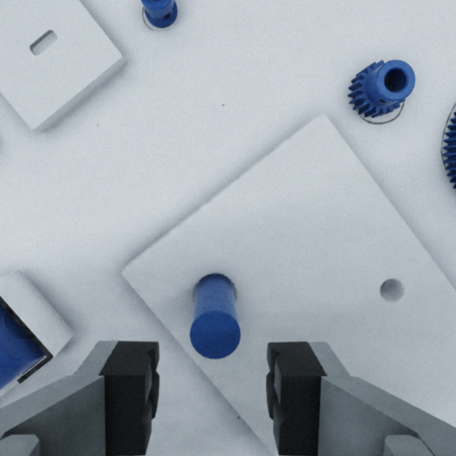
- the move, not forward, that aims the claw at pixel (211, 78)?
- 0.1 cm to the left, 9.1 cm up
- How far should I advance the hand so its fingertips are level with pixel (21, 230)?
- 6.2 cm
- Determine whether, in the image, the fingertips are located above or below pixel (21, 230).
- below
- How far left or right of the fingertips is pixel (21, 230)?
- 8.4 cm to the left
